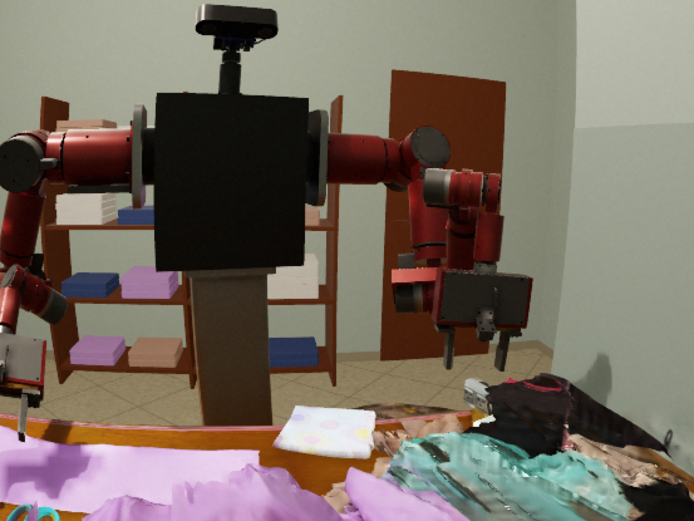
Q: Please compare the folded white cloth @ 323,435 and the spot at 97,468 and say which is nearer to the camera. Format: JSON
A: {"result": "spot at 97,468"}
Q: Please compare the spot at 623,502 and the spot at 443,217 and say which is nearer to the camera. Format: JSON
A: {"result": "spot at 623,502"}
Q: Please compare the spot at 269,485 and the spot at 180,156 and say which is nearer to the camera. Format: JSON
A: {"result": "spot at 269,485"}
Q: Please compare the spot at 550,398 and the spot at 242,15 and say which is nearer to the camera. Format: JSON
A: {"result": "spot at 550,398"}
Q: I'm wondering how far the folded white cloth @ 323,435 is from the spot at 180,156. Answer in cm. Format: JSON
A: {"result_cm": 53}
